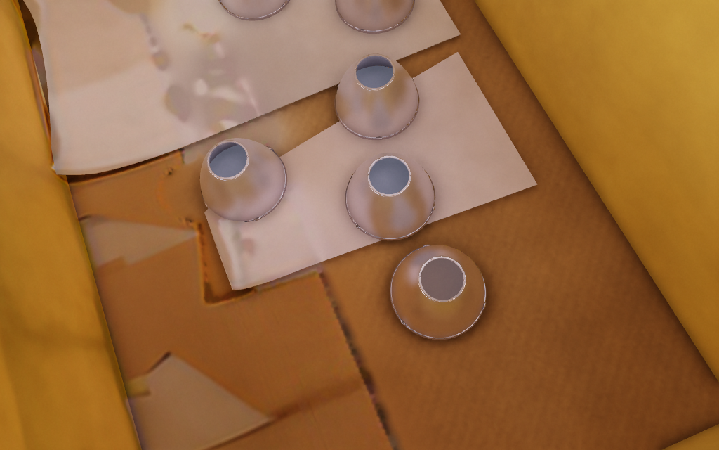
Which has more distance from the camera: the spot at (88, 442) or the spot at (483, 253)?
the spot at (483, 253)

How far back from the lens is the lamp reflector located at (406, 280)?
around 38.2 cm

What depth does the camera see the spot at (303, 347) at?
around 41.0 cm

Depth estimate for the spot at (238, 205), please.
around 41.9 cm

